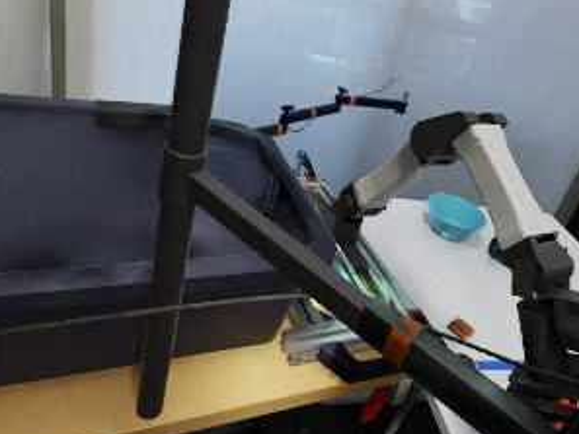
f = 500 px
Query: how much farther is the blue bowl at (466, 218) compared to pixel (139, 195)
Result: about 65.1 centimetres
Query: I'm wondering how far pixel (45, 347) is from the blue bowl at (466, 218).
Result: about 112.3 centimetres
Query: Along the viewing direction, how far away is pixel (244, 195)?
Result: about 82.5 centimetres
